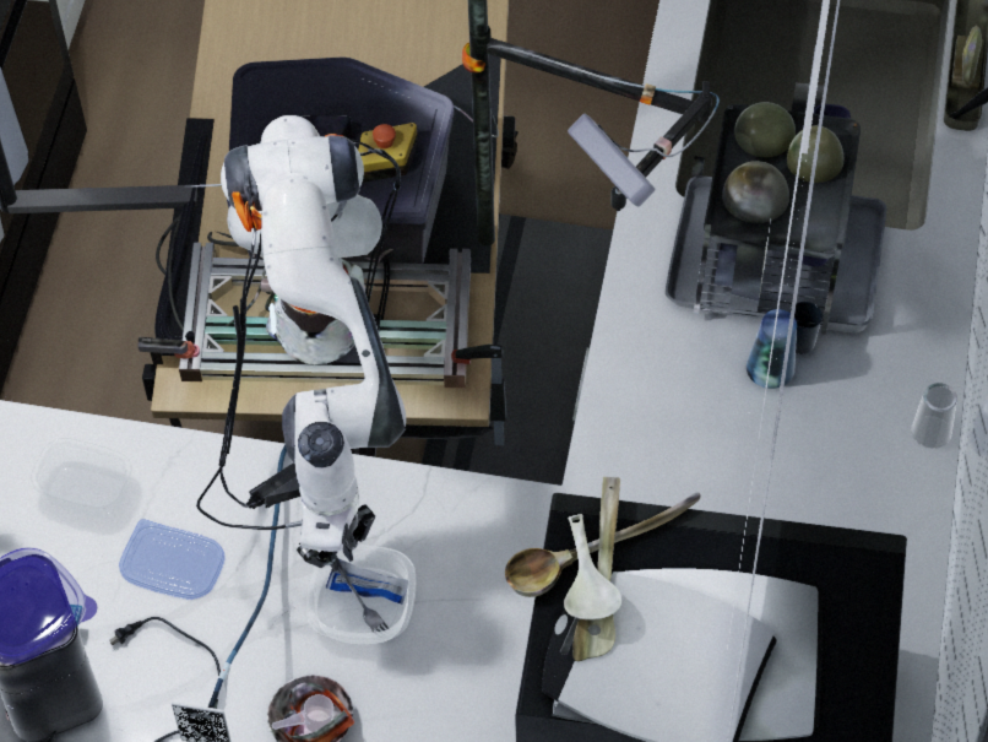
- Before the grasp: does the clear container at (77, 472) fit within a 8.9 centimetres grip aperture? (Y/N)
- N.
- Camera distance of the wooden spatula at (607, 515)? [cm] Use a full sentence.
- Looking through the camera, the wooden spatula at (607, 515) is about 357 centimetres away.
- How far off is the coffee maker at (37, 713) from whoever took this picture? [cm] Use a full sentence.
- The coffee maker at (37, 713) has a depth from the camera of 368 centimetres.
